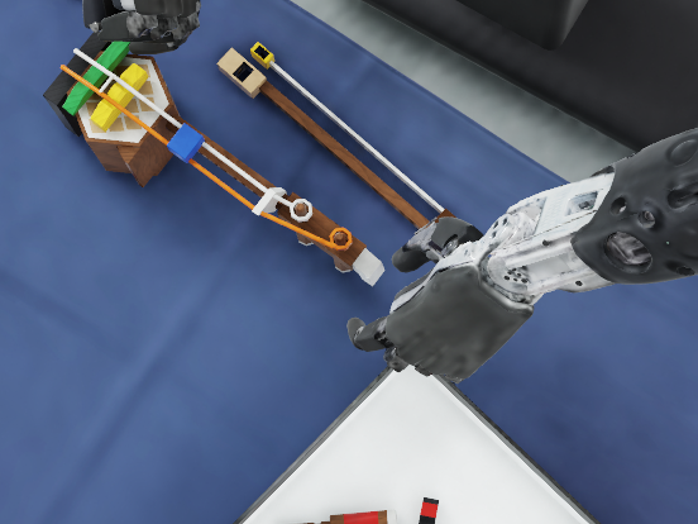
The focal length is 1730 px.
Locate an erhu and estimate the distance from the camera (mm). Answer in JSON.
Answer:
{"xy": [138, 148], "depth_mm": 1308}

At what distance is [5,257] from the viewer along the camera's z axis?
1.382 meters

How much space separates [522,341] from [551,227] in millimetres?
263

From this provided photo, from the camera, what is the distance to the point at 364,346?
3.985ft

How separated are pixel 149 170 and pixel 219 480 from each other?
0.250 m

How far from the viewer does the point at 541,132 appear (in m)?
2.123

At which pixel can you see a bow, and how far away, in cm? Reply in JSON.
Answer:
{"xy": [226, 65], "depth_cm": 139.1}

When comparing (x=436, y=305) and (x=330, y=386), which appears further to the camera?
(x=330, y=386)

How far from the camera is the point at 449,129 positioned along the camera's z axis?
1.390 m

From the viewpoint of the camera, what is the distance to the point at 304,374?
135.4 centimetres

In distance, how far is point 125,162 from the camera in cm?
130.9

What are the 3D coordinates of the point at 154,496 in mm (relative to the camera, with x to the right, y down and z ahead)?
(-151, 182, 1338)

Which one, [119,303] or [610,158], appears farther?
[610,158]

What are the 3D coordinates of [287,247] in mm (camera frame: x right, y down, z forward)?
(-49, -12, 1375)

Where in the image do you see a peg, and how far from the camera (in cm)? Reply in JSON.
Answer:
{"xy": [352, 523], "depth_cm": 130.8}

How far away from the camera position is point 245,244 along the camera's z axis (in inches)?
54.19

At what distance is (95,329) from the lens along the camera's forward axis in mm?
1367

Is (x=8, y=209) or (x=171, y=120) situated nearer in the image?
(x=171, y=120)

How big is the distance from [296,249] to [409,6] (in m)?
0.742

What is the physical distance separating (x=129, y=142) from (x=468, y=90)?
0.898 meters
